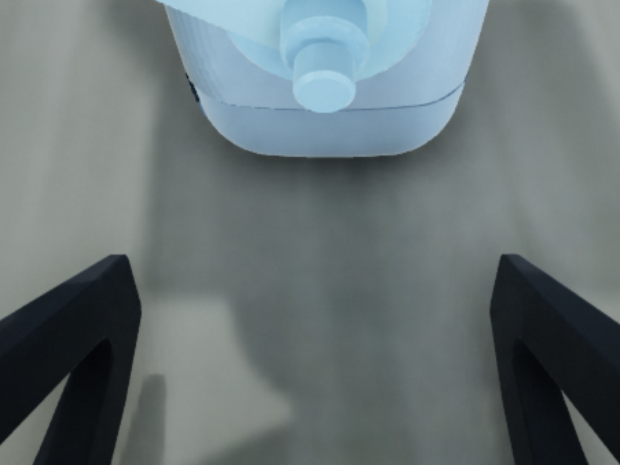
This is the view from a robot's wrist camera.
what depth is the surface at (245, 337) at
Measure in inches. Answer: Approx. 4.9 inches
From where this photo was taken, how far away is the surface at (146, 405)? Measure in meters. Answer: Approx. 0.118 meters
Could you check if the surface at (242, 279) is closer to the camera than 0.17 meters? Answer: Yep
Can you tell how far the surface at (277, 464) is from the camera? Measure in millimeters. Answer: Approx. 112 millimeters
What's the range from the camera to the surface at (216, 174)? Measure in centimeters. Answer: Approx. 14.2 centimeters
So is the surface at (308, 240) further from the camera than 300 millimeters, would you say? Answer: Nope
